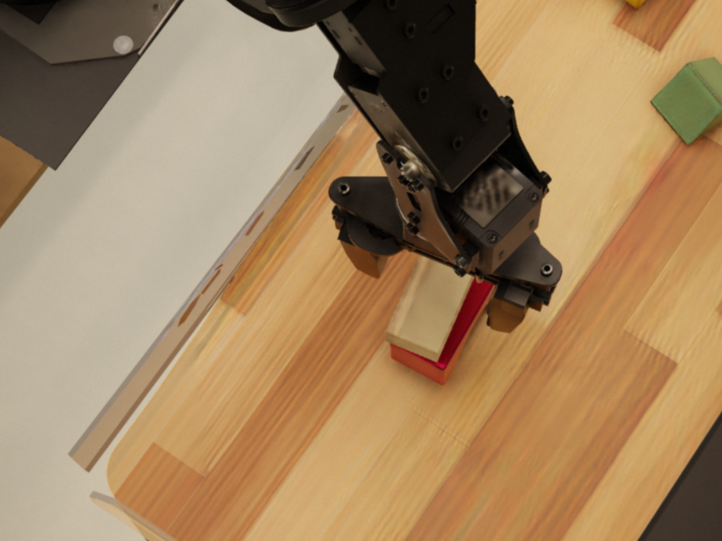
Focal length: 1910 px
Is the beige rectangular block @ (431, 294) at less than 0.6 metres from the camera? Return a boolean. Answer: false
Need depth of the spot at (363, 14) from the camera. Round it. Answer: 0.63 metres
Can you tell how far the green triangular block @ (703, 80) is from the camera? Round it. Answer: 0.90 metres
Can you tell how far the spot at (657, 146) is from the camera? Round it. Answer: 0.92 metres
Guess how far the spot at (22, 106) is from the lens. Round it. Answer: 0.88 metres
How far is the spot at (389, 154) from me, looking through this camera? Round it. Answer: 0.67 metres
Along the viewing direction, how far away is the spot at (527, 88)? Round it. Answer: 0.93 metres
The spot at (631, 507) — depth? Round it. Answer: 0.86 metres
